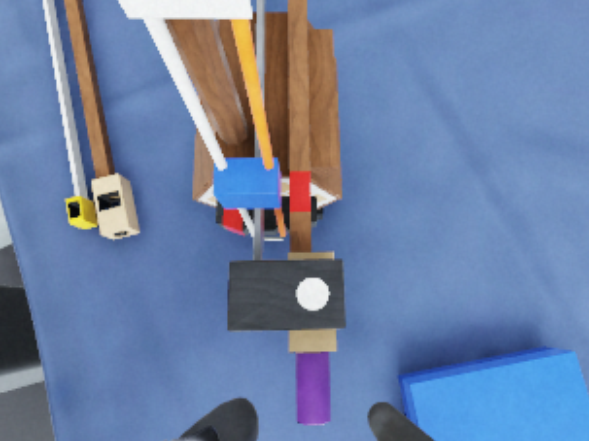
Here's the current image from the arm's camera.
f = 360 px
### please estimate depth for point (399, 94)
~10.7 inches

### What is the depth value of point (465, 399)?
~7.6 inches

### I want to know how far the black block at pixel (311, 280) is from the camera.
~4.9 inches

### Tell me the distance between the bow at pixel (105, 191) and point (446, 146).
~9.3 inches

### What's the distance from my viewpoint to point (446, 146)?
~10.3 inches

